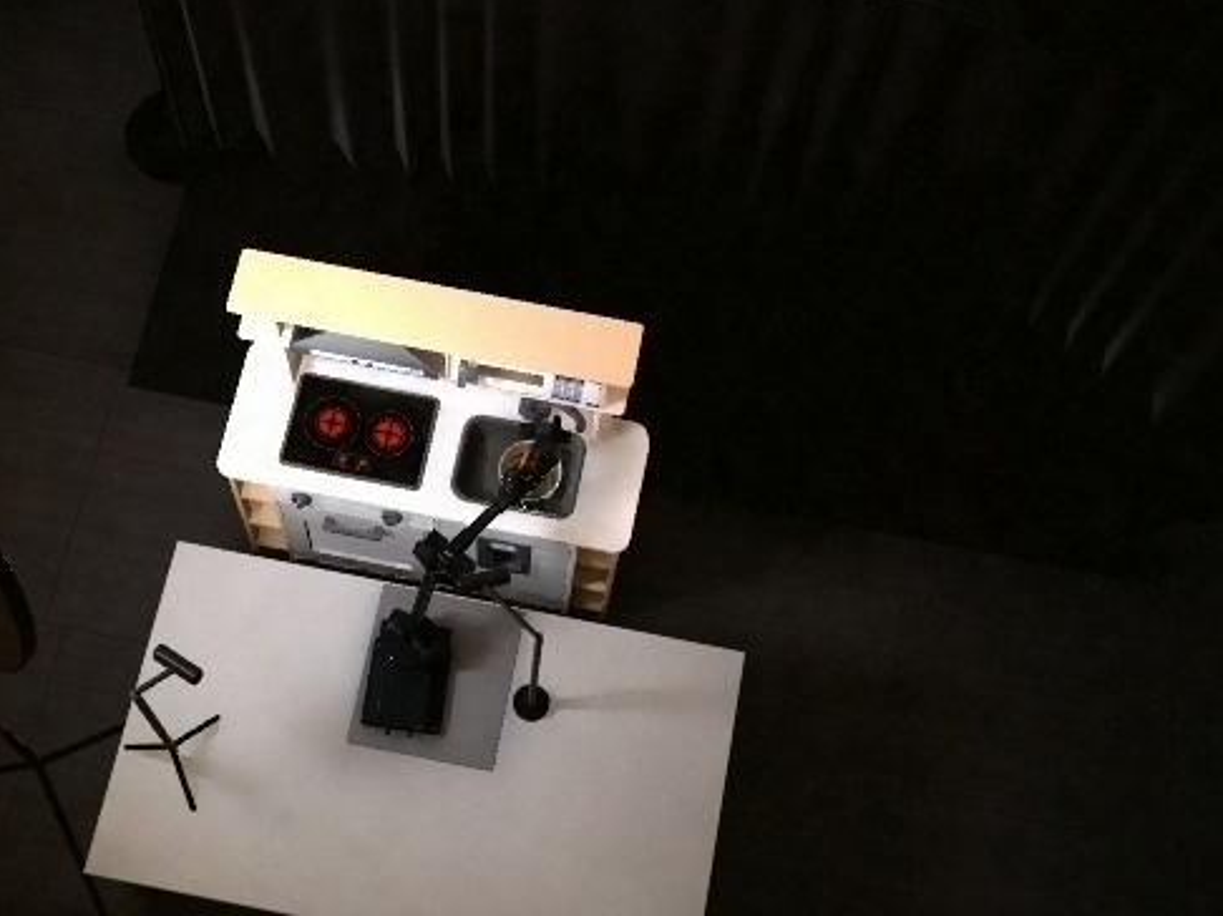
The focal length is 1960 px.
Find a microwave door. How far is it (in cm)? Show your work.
Location: (499, 373)
Edge pixels: (450, 369), (598, 396)
Apparent size = √((598 − 450)² + (396 − 369)²) = 150 px
Actual size ≈ 26.9 cm
Distance from the camera = focal length × actual size ÷ apparent size = 1960 × 26.9 ÷ 150 = 351.5 cm
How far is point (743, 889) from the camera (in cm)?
400.9
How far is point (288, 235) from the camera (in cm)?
455.0
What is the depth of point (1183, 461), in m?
4.424
